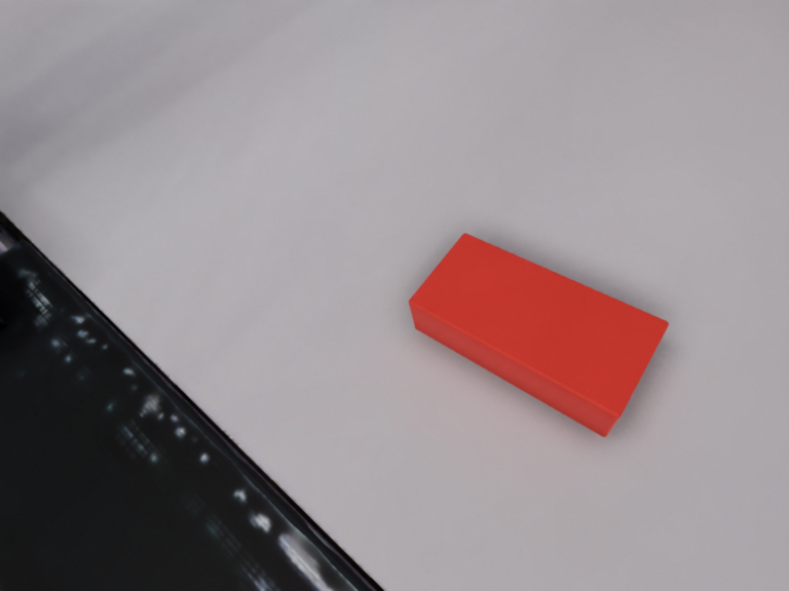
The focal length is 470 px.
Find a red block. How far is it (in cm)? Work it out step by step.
Position in the image: (574, 354)
Edge pixels: (431, 272), (638, 381)
Span in pixels = √((638 - 431)² + (381 - 272)²) = 234 px
Physical span ≈ 4.9 cm
Depth = focal length · physical span / span in pixels = 470 · 4.9 / 234 = 9.8 cm
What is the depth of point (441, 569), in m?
0.091
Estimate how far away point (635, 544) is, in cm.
8.9
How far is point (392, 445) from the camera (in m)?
0.106
